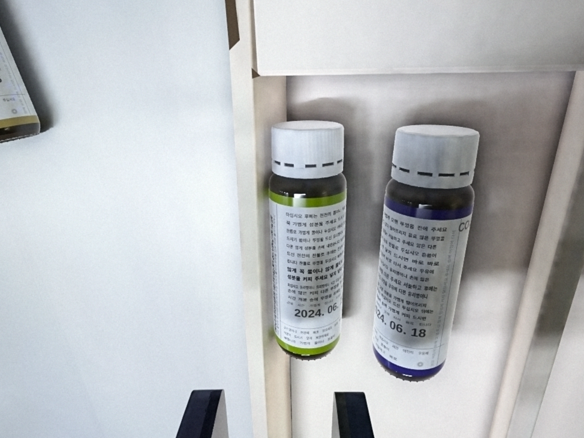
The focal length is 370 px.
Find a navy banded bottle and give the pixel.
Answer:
[407, 271]

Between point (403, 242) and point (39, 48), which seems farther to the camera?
point (39, 48)

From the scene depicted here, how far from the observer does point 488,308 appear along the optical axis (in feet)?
0.422

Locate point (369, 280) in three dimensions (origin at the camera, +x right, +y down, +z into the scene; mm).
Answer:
(29, 22, 137)

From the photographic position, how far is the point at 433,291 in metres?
0.105

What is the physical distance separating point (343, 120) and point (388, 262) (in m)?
0.047

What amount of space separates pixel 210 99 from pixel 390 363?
0.106 meters

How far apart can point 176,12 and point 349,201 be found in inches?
3.34

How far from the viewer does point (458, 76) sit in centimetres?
10.6

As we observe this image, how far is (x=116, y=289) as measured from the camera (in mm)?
175

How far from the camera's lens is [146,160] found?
14.5 centimetres

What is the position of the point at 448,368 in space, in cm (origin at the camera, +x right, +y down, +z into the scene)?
(5.9, 5.6, 14.1)

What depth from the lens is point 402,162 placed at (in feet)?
0.325

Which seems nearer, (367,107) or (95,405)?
(367,107)

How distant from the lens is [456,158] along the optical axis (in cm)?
9.3

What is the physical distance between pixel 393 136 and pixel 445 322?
59mm

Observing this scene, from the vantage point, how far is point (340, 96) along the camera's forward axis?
11.6 centimetres

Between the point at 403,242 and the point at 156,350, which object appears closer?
the point at 403,242
